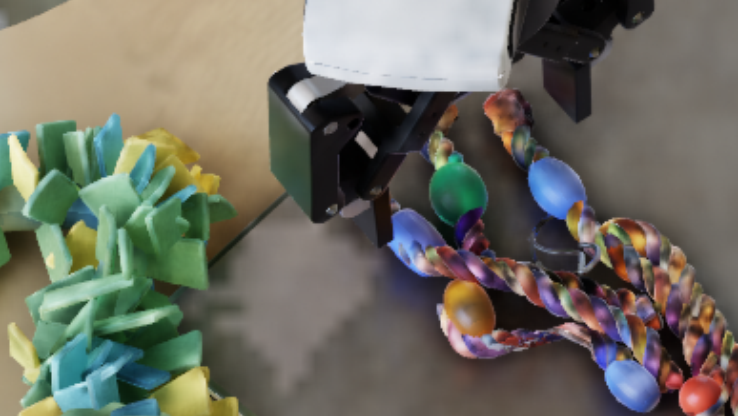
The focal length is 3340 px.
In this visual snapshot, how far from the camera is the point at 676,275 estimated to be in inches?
47.94

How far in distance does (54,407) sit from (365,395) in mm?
118

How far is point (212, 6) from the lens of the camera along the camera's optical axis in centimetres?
132.8

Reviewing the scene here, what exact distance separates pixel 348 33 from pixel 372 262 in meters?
0.226

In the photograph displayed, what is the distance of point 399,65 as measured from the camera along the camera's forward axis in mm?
1024

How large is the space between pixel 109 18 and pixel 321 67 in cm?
30.8

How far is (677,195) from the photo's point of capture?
4.091 feet

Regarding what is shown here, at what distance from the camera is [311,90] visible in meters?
1.124

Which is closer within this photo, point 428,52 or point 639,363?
point 428,52

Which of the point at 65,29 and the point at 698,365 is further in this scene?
the point at 65,29

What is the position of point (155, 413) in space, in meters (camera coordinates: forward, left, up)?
(1.150, 0.074, -0.071)

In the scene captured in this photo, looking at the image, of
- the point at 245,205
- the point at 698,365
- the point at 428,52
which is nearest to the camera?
the point at 428,52

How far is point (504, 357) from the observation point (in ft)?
3.985

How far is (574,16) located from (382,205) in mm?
97

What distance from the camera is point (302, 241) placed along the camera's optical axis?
49.04 inches

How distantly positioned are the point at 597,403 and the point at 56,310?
0.199m

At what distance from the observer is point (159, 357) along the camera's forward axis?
119.8 centimetres

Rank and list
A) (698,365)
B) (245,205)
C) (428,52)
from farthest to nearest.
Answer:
(245,205) > (698,365) > (428,52)

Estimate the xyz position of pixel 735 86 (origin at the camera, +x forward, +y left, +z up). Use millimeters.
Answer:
(1271, -139, 46)

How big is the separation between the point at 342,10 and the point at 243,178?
0.264 meters

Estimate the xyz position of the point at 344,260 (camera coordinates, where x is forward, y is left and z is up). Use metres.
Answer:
(1.240, 0.009, -0.019)

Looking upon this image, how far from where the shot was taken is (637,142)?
1.260 metres
